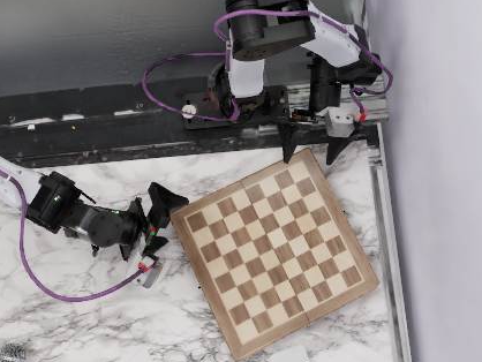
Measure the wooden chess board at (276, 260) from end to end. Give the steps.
Physical size ≈ 29.2 cm
Endpoints: (237, 180), (308, 324)
Size in the image = √((308 - 237)² + (324 - 180)²) = 161 px
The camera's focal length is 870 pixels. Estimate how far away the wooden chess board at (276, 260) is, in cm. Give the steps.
Distance = focal length × physical size / size in the image = 870 × 29.2 / 161 = 157.8 cm
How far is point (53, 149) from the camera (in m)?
1.65
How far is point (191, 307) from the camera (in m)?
1.57
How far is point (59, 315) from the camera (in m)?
1.55
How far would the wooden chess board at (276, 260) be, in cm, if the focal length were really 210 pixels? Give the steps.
Distance = focal length × physical size / size in the image = 210 × 29.2 / 161 = 38.1 cm
